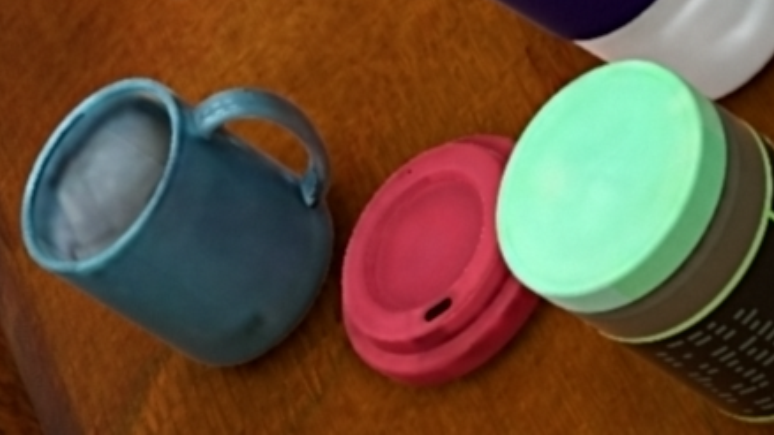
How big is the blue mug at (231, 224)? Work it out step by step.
True span ≈ 11.3 cm
Edges: (63, 120), (323, 281)
Span in the image = sqrt((323 - 63)^2 + (281 - 120)^2) = 306 px
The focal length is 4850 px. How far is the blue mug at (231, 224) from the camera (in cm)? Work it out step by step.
Depth = focal length * true span / span in the image = 4850 * 11.3 / 306 = 179.1 cm
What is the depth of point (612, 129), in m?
1.553
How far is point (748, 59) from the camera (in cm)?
167.0
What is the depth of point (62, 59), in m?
2.003
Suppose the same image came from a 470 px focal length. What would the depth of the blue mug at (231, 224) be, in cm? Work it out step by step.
Depth = focal length * true span / span in the image = 470 * 11.3 / 306 = 17.4 cm
